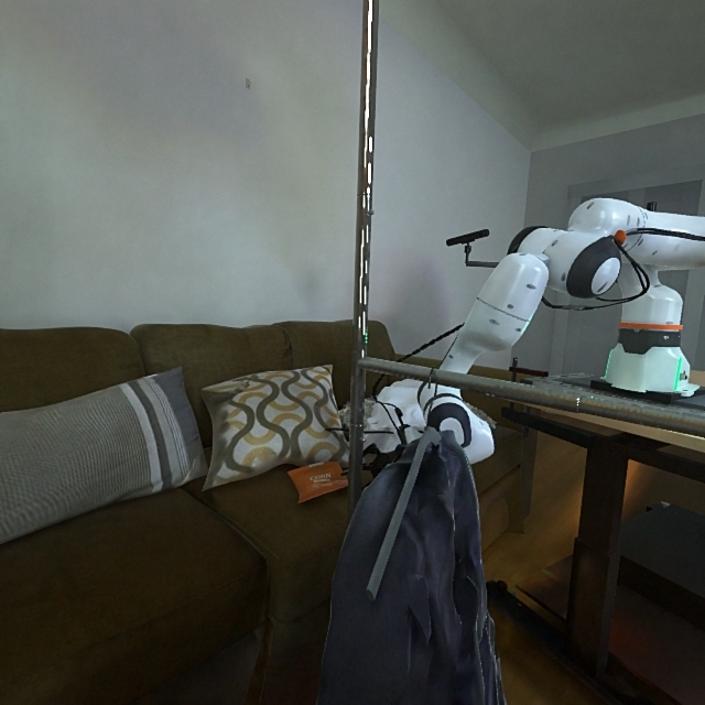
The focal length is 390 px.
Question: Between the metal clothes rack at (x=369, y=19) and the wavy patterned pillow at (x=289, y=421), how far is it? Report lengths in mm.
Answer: 875

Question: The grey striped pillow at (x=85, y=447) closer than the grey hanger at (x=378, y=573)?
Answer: no

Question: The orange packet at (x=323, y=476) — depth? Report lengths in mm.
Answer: 990

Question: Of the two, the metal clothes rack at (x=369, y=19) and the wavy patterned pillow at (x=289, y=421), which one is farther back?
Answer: wavy patterned pillow

